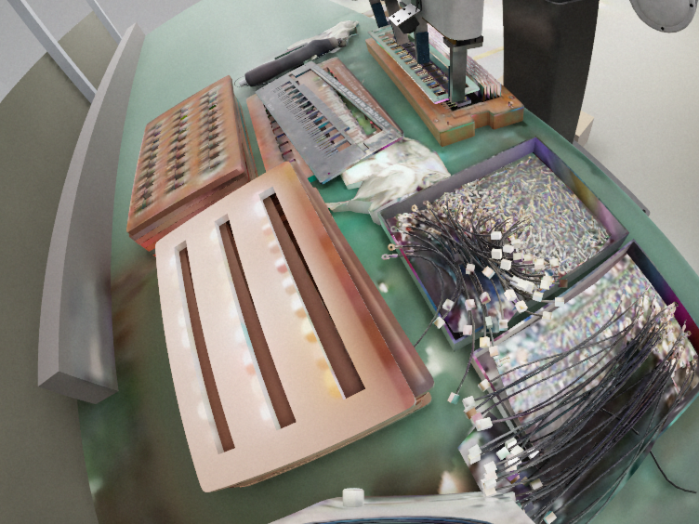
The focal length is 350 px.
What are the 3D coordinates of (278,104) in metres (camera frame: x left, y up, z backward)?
(0.126, 0.279, -0.577)

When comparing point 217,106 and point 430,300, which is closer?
point 430,300

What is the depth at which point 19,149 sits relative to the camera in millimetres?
525

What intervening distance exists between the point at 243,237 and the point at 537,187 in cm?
34.2

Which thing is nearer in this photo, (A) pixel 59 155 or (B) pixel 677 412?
(B) pixel 677 412

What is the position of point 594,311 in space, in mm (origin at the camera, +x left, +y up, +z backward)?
(-240, -49, -287)

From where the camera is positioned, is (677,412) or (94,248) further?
(94,248)

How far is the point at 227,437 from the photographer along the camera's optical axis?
0.272 meters

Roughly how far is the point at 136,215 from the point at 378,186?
348 mm

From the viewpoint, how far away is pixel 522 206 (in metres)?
0.363

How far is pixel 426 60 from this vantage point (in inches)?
17.89

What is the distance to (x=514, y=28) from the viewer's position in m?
0.506

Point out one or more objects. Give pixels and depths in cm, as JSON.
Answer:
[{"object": "dark grey electric screwdriver", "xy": [318, 45], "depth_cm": 63.2}, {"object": "dark screw tray", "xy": [488, 167], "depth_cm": 39.2}]

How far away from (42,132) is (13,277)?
1.518 ft

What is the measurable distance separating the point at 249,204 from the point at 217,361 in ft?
0.580

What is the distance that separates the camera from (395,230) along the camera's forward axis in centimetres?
36.4

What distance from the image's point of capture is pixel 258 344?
0.308m

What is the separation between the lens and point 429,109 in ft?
1.476
